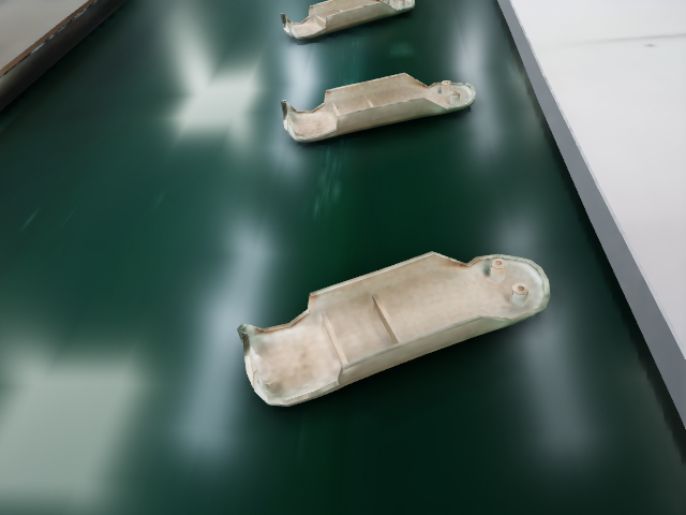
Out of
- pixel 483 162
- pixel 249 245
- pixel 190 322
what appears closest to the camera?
pixel 190 322

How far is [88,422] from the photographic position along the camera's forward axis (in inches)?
5.78

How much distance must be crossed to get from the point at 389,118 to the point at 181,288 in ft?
0.401

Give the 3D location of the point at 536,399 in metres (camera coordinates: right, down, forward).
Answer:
(0.051, 0.037, 0.137)

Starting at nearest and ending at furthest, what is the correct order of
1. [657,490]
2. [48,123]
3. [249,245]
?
1. [657,490]
2. [249,245]
3. [48,123]

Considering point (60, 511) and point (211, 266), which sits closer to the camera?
point (60, 511)

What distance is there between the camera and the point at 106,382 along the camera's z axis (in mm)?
156

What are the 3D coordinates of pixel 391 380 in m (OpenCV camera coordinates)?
(0.014, 0.034, 0.146)

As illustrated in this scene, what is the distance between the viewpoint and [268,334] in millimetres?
157

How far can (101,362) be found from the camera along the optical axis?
162 millimetres

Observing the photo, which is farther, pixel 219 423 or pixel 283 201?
pixel 283 201

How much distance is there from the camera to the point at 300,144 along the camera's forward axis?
0.808ft

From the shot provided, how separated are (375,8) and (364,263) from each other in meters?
0.230

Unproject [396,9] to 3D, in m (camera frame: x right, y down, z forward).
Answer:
(0.037, -0.171, 0.361)

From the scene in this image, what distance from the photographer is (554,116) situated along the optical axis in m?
0.226

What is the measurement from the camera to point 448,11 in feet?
1.163

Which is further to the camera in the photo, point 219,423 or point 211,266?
point 211,266

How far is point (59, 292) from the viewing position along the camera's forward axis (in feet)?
0.616

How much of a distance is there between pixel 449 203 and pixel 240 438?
0.115 m

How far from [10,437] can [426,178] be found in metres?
0.166

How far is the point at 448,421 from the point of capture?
0.444 feet

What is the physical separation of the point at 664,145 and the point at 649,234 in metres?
0.053

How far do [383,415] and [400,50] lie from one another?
9.54 inches
